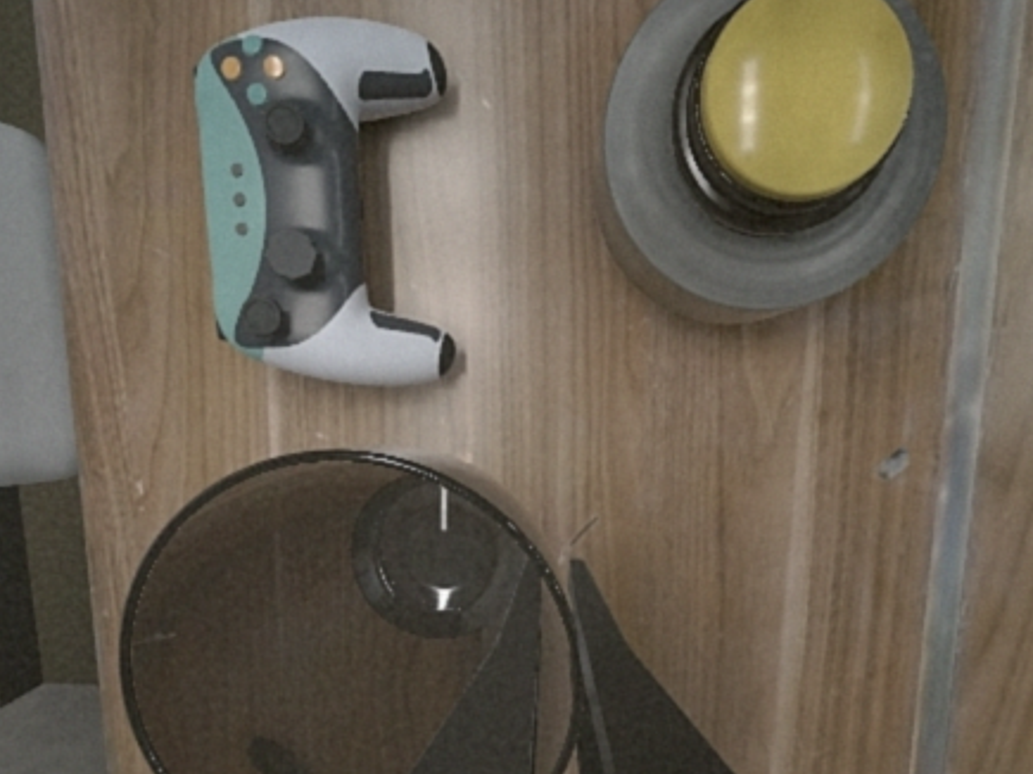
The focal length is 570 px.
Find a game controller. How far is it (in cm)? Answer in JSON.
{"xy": [283, 174], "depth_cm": 24.0}
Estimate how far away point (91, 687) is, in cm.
127.5
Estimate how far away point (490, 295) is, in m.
0.290
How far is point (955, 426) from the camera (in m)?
0.292
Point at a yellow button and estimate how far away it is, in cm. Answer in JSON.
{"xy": [777, 105], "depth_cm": 19.4}
